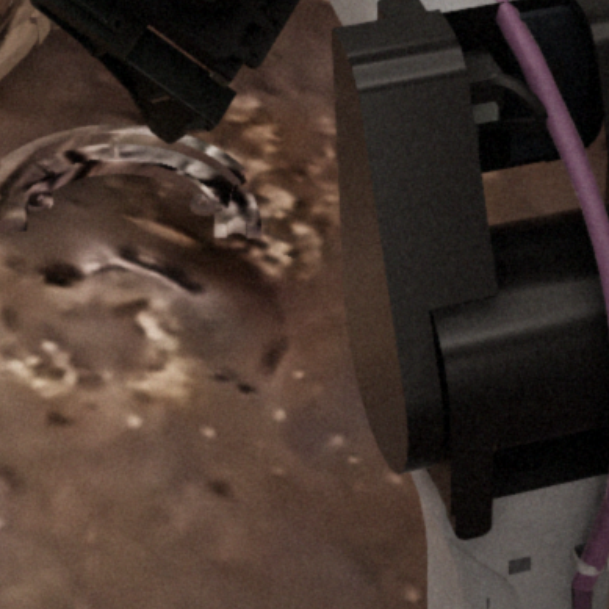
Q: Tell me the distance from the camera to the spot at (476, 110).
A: Roughly 48.0 cm.
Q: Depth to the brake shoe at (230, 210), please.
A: Roughly 94.1 cm.
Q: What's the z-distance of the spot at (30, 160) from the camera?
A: Roughly 94.9 cm.
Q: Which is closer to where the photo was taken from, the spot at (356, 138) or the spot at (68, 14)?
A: The spot at (356, 138).
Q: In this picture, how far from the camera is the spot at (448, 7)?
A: Roughly 49.2 cm.
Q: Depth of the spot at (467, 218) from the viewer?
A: Roughly 48.0 cm.
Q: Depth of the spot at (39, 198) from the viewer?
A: Roughly 94.7 cm.
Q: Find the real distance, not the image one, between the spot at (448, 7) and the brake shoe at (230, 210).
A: Roughly 45.6 cm.
